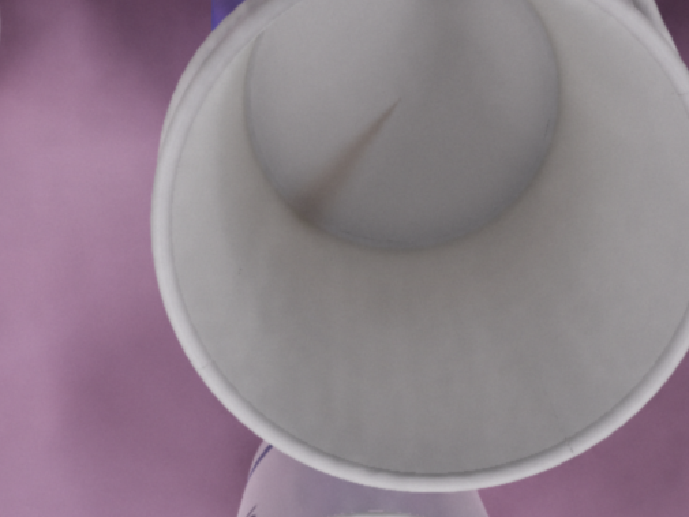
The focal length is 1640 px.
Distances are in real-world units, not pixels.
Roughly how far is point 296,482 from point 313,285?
9.0 cm

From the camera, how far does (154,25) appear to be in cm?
36.7

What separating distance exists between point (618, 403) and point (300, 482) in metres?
0.135

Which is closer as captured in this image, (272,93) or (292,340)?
(292,340)

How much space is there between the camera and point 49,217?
38.1 cm

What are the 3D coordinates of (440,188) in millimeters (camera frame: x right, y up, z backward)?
(17, 12, -290)

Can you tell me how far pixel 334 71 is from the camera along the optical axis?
0.283 m

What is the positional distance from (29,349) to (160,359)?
0.031 m

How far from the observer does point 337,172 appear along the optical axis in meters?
0.289

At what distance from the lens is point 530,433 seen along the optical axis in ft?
0.739

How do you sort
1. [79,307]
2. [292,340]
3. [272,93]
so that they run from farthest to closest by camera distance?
[79,307]
[272,93]
[292,340]

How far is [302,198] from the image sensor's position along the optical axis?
0.290m

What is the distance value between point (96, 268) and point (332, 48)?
12.3 cm

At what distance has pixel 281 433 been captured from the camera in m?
0.218

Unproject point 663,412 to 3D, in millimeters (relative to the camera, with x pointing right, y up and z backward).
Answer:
(78, -37, -400)

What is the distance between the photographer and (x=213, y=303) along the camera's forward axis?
0.225 m

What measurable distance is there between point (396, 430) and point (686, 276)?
46 millimetres

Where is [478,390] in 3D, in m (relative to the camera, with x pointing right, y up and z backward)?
(0.020, -0.019, -0.240)

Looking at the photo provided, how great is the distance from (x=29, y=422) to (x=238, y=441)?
50mm

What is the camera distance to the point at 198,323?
21.5 centimetres

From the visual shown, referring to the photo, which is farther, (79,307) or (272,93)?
(79,307)

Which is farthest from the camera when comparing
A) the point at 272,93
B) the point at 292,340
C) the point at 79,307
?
the point at 79,307
